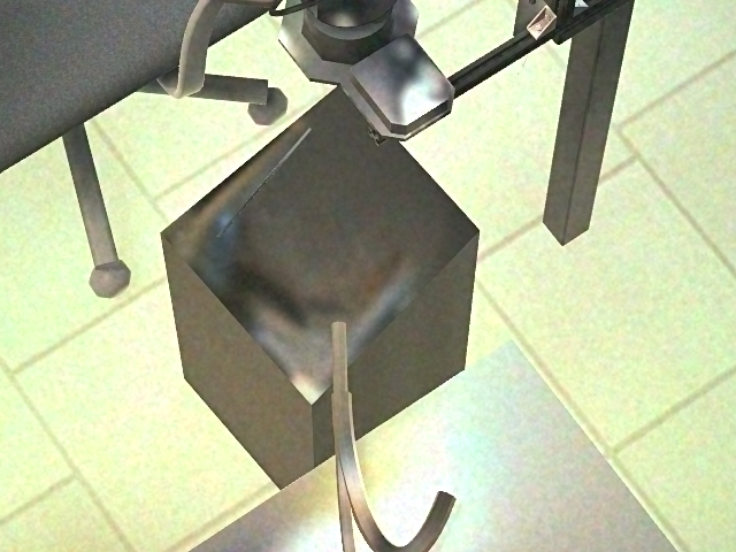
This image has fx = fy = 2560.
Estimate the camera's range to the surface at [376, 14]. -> 2.88 m
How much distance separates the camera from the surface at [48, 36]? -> 3.33 m
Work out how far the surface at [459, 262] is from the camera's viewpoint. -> 3.19 m
